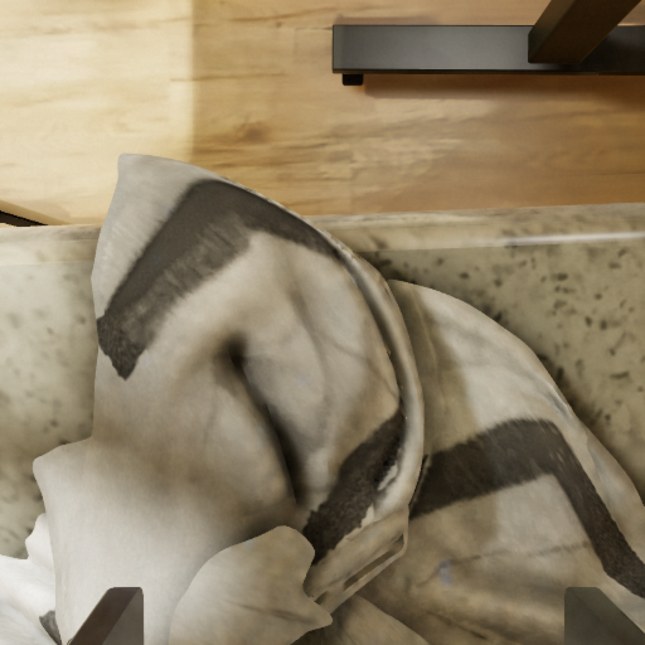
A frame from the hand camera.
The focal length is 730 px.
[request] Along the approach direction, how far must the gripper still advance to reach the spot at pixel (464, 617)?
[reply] Still 0.040 metres.
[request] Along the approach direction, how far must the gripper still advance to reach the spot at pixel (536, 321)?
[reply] Still 0.062 metres.
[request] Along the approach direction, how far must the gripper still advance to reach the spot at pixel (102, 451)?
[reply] Still 0.024 metres.
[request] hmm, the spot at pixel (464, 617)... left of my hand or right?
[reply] Hmm, right.
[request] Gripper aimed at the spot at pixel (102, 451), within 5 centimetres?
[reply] No.
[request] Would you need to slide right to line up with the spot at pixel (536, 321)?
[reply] Yes.
